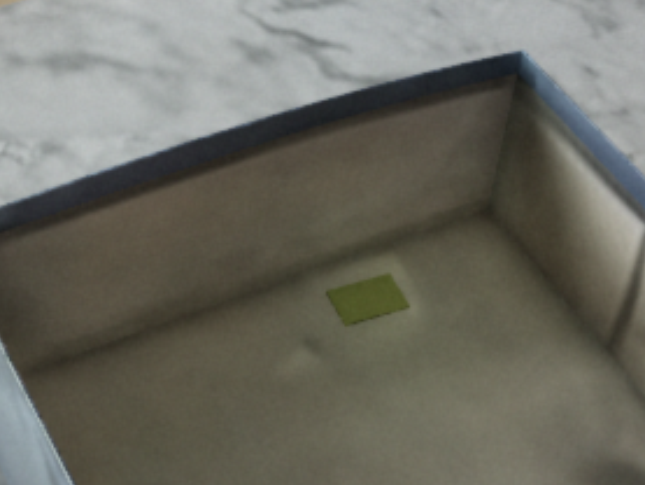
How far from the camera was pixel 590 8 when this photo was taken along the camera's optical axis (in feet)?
3.323

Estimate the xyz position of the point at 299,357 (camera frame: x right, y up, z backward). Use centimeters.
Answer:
(-1.2, -5.8, -78.1)

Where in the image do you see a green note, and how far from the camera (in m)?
(362, 306), 0.805 m

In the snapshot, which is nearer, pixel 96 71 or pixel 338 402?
pixel 338 402

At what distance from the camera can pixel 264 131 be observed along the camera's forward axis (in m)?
0.738

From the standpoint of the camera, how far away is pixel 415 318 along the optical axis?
2.639 ft

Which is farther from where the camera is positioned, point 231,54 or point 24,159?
point 231,54

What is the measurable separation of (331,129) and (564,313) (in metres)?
0.165

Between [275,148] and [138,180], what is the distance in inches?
2.86

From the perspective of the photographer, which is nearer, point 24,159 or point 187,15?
point 24,159

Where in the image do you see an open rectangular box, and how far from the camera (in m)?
[587, 367], 0.789 m

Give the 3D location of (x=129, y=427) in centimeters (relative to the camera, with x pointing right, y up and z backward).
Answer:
(-9.2, -8.8, -74.3)

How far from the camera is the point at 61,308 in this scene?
745 mm

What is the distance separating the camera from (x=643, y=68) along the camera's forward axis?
0.971 metres

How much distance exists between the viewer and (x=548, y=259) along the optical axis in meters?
0.823

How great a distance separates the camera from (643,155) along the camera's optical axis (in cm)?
91.2

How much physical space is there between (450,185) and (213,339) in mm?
157

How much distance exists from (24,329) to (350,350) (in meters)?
0.162

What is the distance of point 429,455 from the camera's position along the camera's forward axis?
74.3cm
